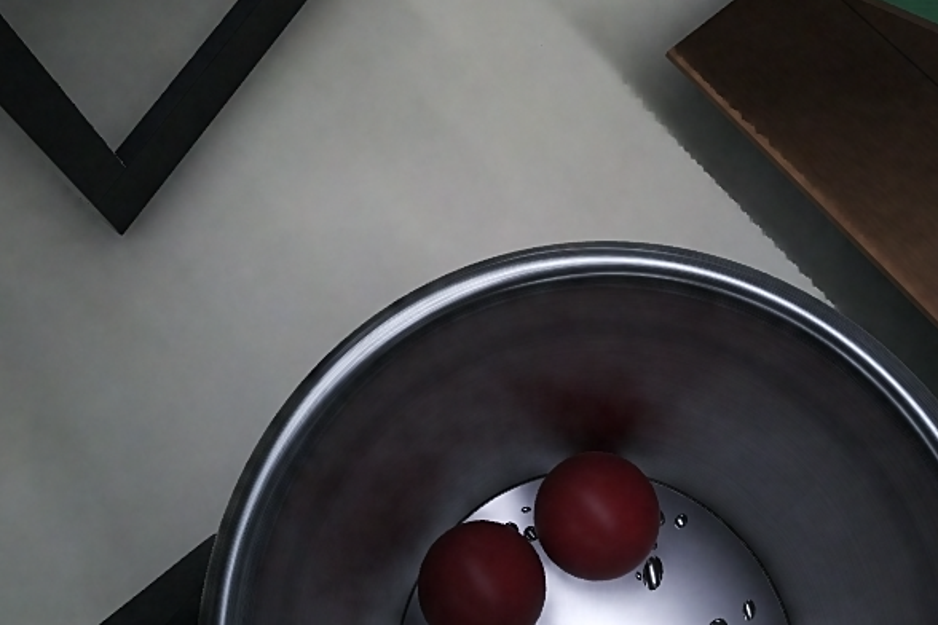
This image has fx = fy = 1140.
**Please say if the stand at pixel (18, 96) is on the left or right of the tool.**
Left

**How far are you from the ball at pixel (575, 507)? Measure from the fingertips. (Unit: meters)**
~0.024 m

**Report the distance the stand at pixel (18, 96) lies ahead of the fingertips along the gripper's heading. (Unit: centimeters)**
~10.0 cm

